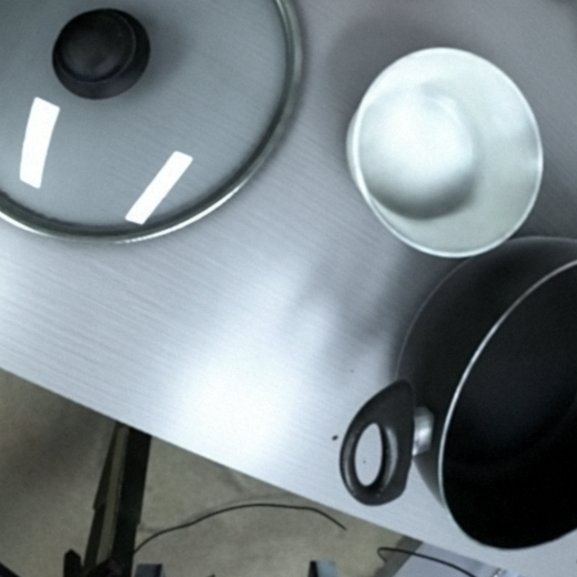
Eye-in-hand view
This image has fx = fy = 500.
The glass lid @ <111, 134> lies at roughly 0.284 m from the camera.
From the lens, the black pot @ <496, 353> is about 0.405 m away.
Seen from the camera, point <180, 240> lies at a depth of 0.337 m.
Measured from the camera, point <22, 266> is 0.318 m away.
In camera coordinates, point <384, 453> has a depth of 0.285 m.
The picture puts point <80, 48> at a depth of 0.240 m.
